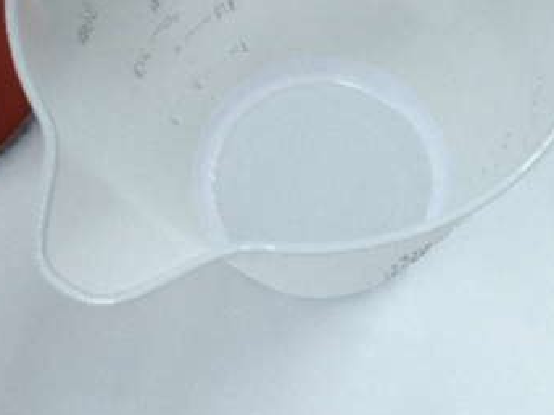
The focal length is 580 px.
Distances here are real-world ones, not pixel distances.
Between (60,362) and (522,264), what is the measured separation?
12.3cm

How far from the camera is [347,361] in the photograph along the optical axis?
0.484 ft

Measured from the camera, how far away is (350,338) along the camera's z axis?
0.149m

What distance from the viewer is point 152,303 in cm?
15.7

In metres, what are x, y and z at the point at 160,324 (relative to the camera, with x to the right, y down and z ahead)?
(-0.029, 0.030, 0.155)

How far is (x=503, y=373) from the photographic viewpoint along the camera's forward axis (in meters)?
0.142

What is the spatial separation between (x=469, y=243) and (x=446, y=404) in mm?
43

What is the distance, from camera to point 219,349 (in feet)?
0.497

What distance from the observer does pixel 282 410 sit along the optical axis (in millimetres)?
145

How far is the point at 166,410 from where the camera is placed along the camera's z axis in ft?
0.487

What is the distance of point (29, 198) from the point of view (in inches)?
6.65

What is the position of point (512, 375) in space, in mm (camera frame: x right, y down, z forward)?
(61, 44, 142)

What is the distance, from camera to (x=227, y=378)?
0.149 meters

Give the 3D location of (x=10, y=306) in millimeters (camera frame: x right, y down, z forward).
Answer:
(-67, 26, 160)
